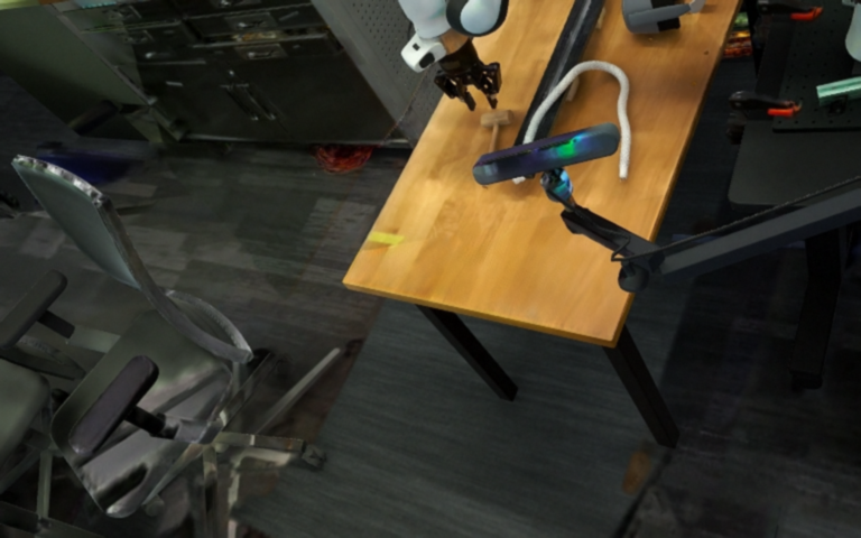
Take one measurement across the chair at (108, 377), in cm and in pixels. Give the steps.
Physical size ~ 54.1 cm
Opposite edges: (53, 441), (183, 292)
Apparent size = sqrt((183 - 53)**2 + (441 - 292)**2) = 198 px
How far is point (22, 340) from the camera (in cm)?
254.5
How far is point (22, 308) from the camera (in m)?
2.058
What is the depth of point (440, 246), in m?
1.509
